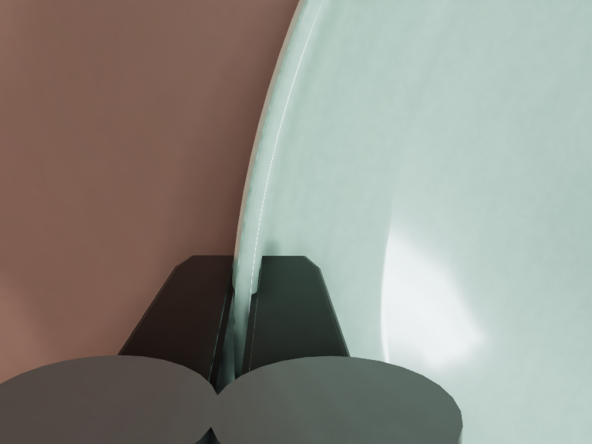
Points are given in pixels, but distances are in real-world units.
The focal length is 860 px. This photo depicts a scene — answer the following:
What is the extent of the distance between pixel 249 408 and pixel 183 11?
8.6 centimetres

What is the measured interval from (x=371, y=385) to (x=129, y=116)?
0.270 feet

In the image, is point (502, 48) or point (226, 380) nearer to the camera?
point (226, 380)

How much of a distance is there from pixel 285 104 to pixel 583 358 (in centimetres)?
8.1

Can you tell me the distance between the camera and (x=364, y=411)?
0.060m

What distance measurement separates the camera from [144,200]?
0.139 m

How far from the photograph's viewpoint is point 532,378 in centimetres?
13.9

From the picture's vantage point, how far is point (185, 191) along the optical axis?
0.141 meters

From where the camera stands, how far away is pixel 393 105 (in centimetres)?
11.7

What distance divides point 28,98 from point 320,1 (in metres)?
0.061

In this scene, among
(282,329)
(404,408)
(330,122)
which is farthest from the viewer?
(330,122)

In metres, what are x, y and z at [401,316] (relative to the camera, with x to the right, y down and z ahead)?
(0.016, 0.014, 0.127)

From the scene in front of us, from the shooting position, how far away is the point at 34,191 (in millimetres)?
133

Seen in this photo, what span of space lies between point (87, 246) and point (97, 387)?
0.254 feet

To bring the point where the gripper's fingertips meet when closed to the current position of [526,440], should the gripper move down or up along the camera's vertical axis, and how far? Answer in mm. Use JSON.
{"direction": "down", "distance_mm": 21}

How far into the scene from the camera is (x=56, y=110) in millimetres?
131

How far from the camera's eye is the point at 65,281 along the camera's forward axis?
0.139m

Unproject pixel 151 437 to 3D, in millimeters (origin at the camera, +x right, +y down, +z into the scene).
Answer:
(-10, 14, 57)

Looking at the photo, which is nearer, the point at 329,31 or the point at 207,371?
the point at 207,371

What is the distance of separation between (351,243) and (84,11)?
0.053m

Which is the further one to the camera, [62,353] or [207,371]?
[62,353]

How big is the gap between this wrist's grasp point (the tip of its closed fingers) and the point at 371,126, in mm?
33

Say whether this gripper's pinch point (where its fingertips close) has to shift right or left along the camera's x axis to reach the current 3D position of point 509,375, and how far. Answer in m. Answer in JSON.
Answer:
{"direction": "right", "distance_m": 0.040}

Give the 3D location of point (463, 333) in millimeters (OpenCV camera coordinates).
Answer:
(26, 17, 132)

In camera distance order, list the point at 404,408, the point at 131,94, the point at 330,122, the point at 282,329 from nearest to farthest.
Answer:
the point at 404,408
the point at 282,329
the point at 330,122
the point at 131,94

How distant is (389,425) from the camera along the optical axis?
59 millimetres

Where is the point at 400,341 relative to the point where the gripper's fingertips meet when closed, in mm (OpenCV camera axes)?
(21, 3, 21)
